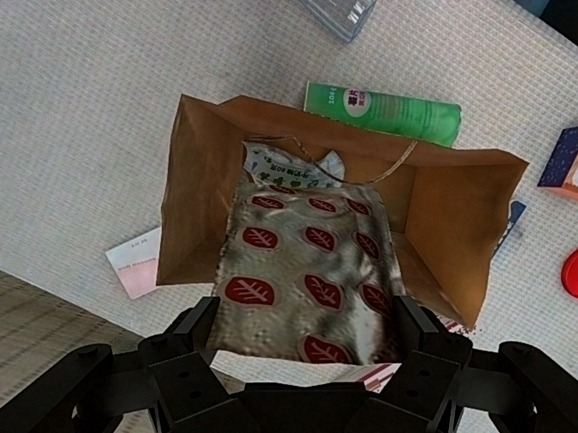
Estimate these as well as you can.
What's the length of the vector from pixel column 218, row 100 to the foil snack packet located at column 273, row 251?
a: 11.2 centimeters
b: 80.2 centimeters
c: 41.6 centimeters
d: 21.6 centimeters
c
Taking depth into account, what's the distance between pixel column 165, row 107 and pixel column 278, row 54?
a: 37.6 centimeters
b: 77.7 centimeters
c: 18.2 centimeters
c
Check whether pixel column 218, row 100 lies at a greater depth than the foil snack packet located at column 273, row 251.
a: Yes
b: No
a
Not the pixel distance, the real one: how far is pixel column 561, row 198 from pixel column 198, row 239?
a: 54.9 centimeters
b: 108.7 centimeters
a
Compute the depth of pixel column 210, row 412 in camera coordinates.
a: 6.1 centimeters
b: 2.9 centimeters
a
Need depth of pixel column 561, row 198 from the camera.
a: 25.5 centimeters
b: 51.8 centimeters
b
